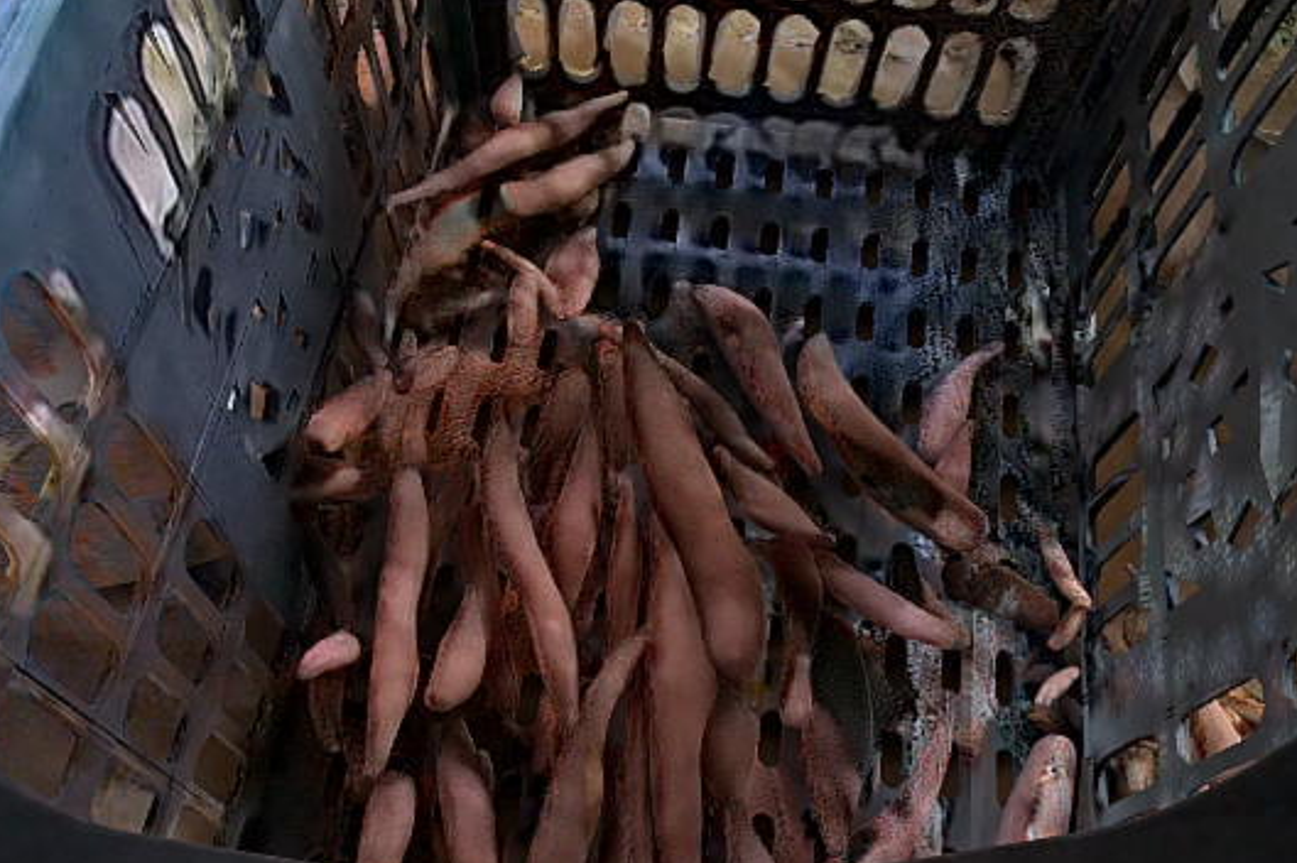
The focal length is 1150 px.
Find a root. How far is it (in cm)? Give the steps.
Pixel: (731, 641)
Edges: (626, 319), (753, 674)
Size in the image = sqrt((753 - 626)**2 + (674 - 319)**2) = 377 px
Actual size ~ 13.1 cm
Distance from the camera = focal length * actual size / size in the image = 1150 * 13.1 / 377 = 40.0 cm
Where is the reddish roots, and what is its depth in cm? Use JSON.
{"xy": [815, 648], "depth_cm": 42.7}
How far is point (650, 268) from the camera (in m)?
0.534
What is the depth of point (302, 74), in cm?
37.1
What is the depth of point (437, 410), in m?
0.516
